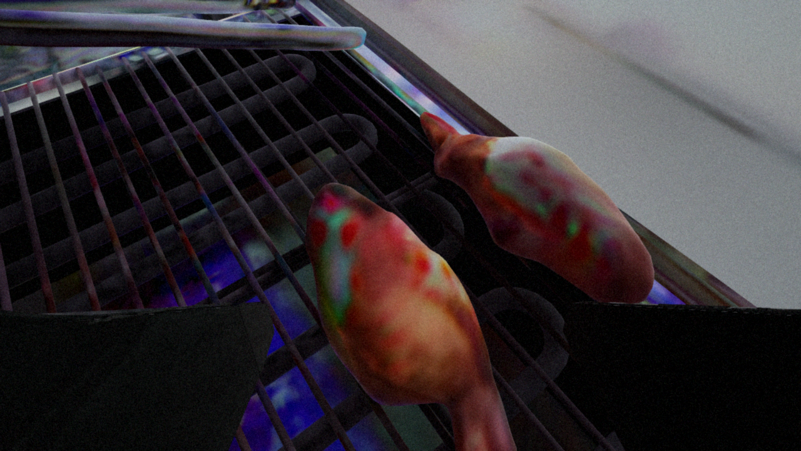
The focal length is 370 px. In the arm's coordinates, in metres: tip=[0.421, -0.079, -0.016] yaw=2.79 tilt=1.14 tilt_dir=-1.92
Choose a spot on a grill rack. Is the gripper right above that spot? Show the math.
Grill rack: pixel (268, 273)
Going straight down, the gripper lands at: (415, 338)
Error right in the picture ≈ -0.074 m
Error up in the picture ≈ 0.044 m
Picture right, in the arm's axes = (cos(yaw), sin(yaw)) = (cos(2.79), sin(2.79)) = (-0.939, 0.344)
Picture up, in the arm's axes = (-sin(yaw), cos(yaw)) = (-0.344, -0.939)
Move = error right * picture right + error up * picture up = -0.074 * (-0.939, 0.344) + 0.044 * (-0.344, -0.939) = (0.054, -0.067) m
Goal = tip + move = (0.421, -0.079) + (0.054, -0.067) = (0.475, -0.146) m
Distance to move = sqrt(0.054^2 + (-0.067)^2) = 0.086 m
Lined up (within 0.02 m)? 0.086 >= 0.02, so no
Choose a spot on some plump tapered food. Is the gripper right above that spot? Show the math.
Plump tapered food: pixel (370, 255)
Going straight down, the gripper lands at: (415, 338)
Error right in the picture ≈ -0.017 m
Error up in the picture ≈ 0.032 m
Picture right, in the arm's axes = (cos(yaw), sin(yaw)) = (cos(2.79), sin(2.79)) = (-0.939, 0.344)
Picture up, in the arm's axes = (-sin(yaw), cos(yaw)) = (-0.344, -0.939)
Move = error right * picture right + error up * picture up = -0.017 * (-0.939, 0.344) + 0.032 * (-0.344, -0.939) = (0.005, -0.036) m
Goal = tip + move = (0.421, -0.079) + (0.005, -0.036) = (0.426, -0.115) m
Distance to move = sqrt(0.005^2 + (-0.036)^2) = 0.036 m
Lined up (within 0.02 m)? 0.036 >= 0.02, so no
